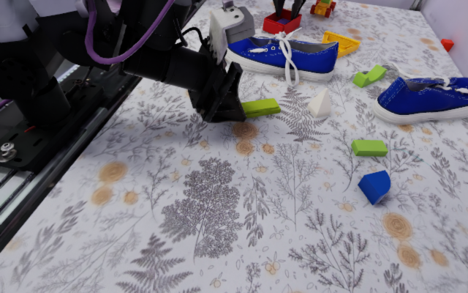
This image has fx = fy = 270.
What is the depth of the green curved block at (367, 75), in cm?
60.2
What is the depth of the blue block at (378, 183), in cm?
38.7
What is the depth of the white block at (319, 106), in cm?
45.8
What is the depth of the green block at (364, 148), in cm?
42.9
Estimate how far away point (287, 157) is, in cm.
43.4
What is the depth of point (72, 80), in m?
0.495
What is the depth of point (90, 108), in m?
0.475
